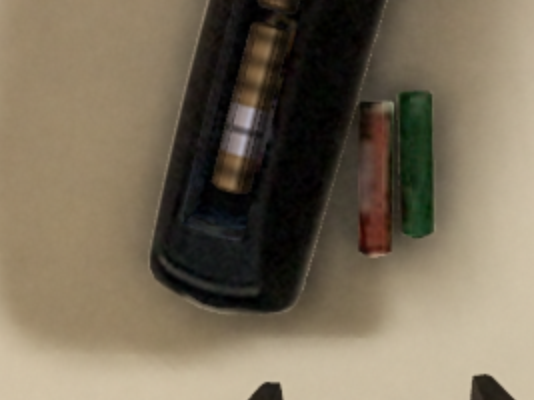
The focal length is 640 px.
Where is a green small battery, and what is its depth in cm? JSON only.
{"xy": [415, 155], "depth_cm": 18.2}
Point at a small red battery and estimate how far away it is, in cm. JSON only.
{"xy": [371, 215], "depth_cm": 18.4}
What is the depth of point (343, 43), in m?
0.171
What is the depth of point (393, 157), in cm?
18.6
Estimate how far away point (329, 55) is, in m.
0.171
